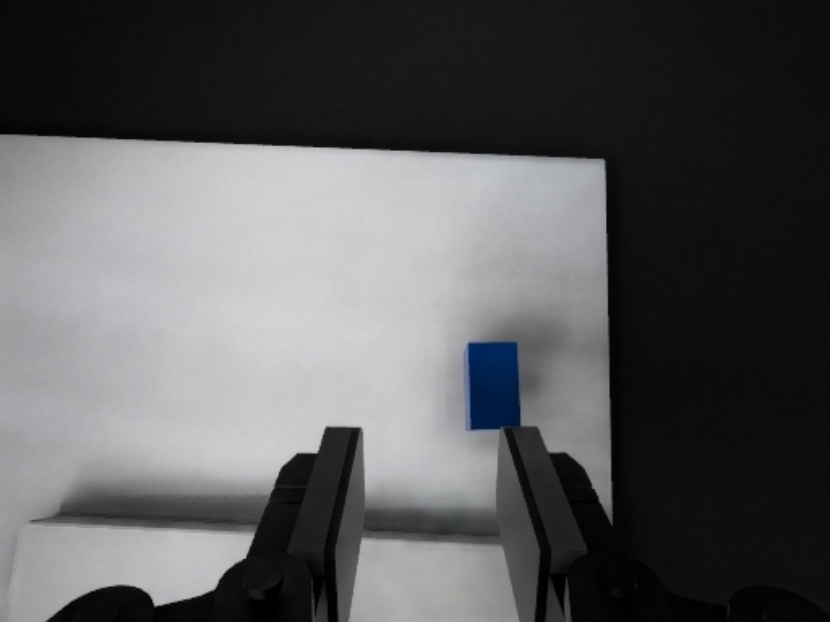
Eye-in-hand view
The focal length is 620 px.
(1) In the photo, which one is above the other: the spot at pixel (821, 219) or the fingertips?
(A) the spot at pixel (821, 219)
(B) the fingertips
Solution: A
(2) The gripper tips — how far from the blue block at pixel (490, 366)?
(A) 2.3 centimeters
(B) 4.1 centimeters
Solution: B
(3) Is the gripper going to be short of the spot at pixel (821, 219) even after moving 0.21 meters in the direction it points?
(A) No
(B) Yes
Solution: A
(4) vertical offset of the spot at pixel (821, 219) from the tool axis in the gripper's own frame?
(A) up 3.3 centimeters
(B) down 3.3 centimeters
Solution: A
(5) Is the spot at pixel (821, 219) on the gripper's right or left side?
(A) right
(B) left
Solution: A
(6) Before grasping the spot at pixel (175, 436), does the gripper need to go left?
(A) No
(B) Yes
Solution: B
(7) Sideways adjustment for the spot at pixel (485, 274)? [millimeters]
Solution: Right 18 millimeters
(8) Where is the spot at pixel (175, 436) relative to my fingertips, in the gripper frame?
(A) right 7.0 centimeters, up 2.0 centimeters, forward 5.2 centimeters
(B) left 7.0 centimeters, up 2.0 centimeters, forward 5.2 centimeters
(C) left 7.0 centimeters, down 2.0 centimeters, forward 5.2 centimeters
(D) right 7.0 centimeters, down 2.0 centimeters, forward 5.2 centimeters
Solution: C
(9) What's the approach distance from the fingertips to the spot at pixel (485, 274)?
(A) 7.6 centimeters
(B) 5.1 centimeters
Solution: A
